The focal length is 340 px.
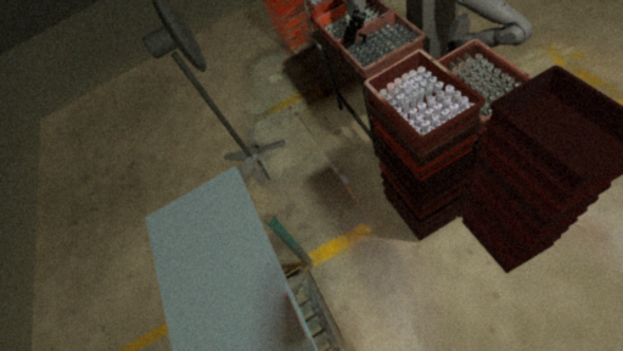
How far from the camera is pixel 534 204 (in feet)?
4.777

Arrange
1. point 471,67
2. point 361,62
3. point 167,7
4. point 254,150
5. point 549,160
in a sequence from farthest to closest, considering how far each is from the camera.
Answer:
1. point 254,150
2. point 361,62
3. point 167,7
4. point 471,67
5. point 549,160

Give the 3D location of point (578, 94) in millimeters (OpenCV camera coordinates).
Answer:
(1038, -315, 1327)

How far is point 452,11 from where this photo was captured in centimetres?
221.9

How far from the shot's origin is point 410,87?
155.0 centimetres

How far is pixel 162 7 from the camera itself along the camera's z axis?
1.791 meters

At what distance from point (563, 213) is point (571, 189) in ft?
0.887

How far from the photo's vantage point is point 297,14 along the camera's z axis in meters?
3.387

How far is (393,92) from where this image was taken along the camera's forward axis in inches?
61.47

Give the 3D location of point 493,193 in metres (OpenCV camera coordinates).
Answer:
(0.932, 0.090, 1.749)

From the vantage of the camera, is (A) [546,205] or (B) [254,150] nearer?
(A) [546,205]

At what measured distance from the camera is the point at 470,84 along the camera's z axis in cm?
162.3

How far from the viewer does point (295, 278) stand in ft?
7.982

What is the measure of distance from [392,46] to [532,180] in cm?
112.2

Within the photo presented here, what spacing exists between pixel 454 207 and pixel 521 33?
103.7cm

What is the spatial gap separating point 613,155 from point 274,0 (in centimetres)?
287.2

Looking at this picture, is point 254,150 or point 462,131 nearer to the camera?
point 462,131
